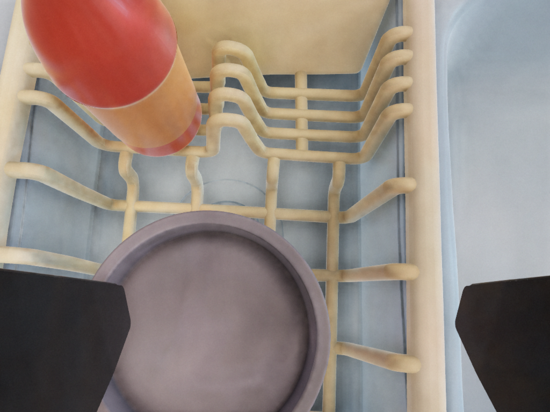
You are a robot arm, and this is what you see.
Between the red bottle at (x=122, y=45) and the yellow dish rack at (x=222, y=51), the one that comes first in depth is the red bottle.
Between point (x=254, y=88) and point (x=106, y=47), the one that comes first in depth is point (x=106, y=47).
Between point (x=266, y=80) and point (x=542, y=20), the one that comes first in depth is point (x=542, y=20).
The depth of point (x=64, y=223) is 0.17m.
